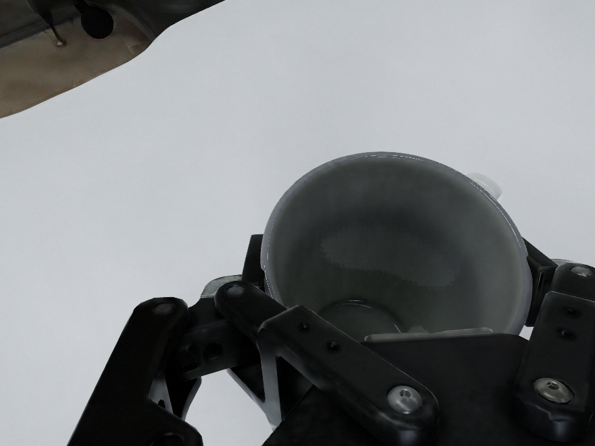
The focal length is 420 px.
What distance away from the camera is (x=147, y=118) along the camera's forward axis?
0.387m

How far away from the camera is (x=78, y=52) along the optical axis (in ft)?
5.530

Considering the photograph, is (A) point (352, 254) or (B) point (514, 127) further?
(B) point (514, 127)

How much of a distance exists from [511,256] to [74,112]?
1.308 ft

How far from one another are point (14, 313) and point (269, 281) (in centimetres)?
24.3

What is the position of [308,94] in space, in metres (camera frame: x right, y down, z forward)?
(0.011, -0.123, 0.399)

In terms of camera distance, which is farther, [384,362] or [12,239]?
[12,239]

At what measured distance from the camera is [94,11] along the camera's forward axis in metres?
1.635

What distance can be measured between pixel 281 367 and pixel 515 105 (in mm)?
379

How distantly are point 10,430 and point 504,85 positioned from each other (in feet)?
1.538

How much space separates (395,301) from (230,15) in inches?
15.75

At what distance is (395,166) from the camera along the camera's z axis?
0.506 ft

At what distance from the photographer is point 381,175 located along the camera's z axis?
159 mm

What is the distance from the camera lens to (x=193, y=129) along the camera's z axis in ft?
1.235

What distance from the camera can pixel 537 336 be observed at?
0.083 meters

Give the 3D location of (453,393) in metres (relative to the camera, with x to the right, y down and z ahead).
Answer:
(0.030, 0.033, 0.078)

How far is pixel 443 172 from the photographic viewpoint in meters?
0.149

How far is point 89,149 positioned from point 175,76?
115 millimetres

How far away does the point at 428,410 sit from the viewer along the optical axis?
0.067 m

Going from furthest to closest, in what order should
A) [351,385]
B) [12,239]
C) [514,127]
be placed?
[514,127] → [12,239] → [351,385]

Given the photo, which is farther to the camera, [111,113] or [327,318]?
[111,113]

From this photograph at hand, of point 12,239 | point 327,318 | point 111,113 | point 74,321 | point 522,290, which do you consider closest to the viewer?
point 522,290

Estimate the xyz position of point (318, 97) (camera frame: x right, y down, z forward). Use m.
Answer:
(0.020, -0.119, 0.396)
